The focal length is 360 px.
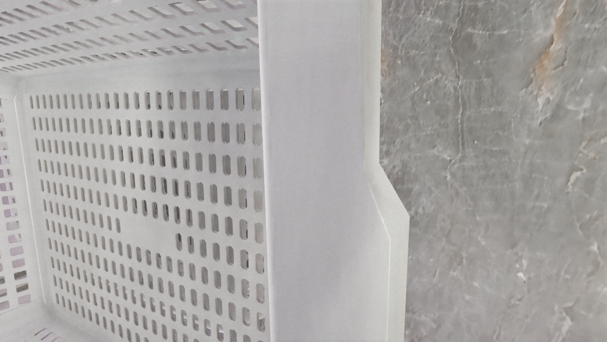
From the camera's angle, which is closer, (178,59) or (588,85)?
(178,59)

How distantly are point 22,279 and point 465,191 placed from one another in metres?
0.35

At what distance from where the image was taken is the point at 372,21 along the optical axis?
0.115ft

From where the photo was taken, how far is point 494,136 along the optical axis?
0.23 metres

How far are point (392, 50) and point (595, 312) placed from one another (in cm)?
20.8

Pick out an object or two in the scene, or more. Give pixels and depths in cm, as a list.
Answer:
- white plastic basket (314,74): 3.6 cm

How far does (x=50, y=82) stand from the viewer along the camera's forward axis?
246 mm

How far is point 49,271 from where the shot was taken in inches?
11.52

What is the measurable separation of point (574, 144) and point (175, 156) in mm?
238

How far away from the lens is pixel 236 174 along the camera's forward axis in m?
0.17

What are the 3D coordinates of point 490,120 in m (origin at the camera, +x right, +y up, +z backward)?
(0.118, 0.032, -0.226)

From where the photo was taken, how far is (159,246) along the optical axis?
21.3 centimetres

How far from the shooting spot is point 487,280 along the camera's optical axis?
0.806 ft

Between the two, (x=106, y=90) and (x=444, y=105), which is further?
(x=444, y=105)

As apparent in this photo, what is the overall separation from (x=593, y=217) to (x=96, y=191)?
0.31 m

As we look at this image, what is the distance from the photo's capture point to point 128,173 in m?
0.22

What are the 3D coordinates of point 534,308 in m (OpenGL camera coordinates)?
(0.152, -0.091, -0.235)

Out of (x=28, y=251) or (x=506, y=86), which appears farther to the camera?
(x=28, y=251)
